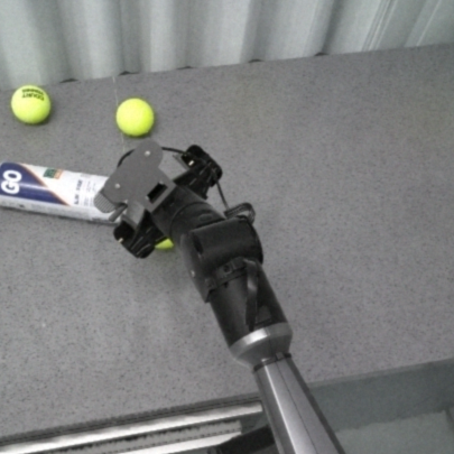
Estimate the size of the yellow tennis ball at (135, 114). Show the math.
Physical span ~ 6.6 cm
Opposite edges: (135, 98), (135, 136)
Apparent span = 136 - 98 = 38 px
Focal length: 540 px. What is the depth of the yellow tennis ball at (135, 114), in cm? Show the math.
Distance from the camera = focal length * physical span / apparent span = 540 * 6.6 / 38 = 93.8 cm
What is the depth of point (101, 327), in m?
0.817
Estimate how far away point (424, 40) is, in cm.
118.5
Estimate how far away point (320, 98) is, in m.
1.091
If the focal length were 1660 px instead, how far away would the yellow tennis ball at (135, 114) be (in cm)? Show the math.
Distance from the camera = focal length * physical span / apparent span = 1660 * 6.6 / 38 = 288.3 cm
